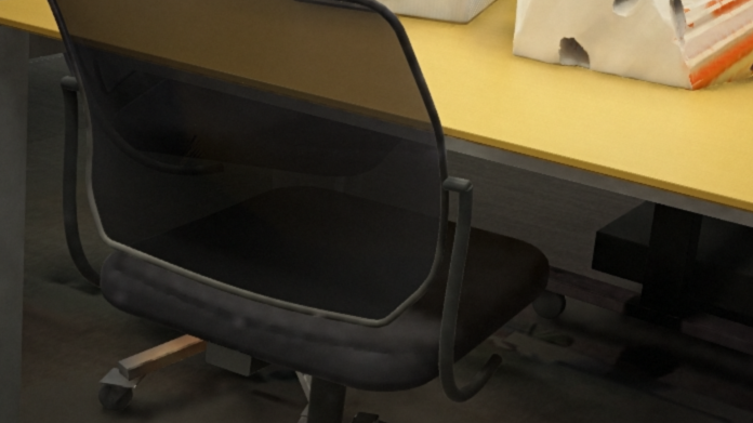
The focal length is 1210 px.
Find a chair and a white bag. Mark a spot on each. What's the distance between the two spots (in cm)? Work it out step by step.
Chair: at (347, 177), depth ≈ 124.1 cm
White bag: at (619, 5), depth ≈ 151.1 cm
Gap in the image plane ≈ 35.4 cm
Depth gap = 151.1 - 124.1 = 27.0 cm
Straight-line distance = √(gap in the image plane² + depth gap²) = √(35.4² + 27.0²) = 44.5 cm
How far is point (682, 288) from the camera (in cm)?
239.3
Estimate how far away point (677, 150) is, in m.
1.228
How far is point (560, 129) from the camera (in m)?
1.255
